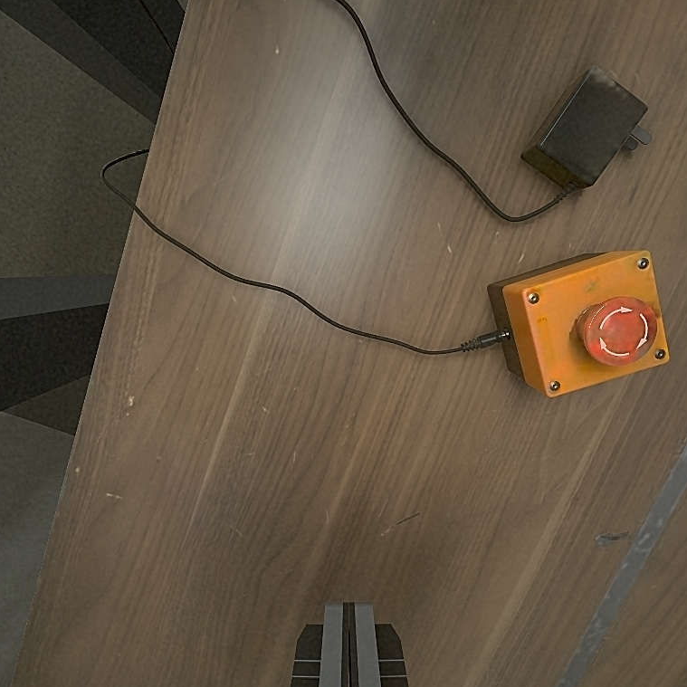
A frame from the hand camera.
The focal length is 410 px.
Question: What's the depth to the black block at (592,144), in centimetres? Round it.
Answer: Approximately 26 centimetres.

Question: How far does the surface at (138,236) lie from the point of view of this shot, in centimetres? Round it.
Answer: 30 centimetres.

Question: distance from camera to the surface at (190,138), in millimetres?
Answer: I'd say 285 millimetres.

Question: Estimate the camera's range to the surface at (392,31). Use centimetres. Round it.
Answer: Close to 27 centimetres.

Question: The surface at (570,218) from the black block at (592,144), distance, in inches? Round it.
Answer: My estimate is 2 inches.

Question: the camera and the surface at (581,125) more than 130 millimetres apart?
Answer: yes

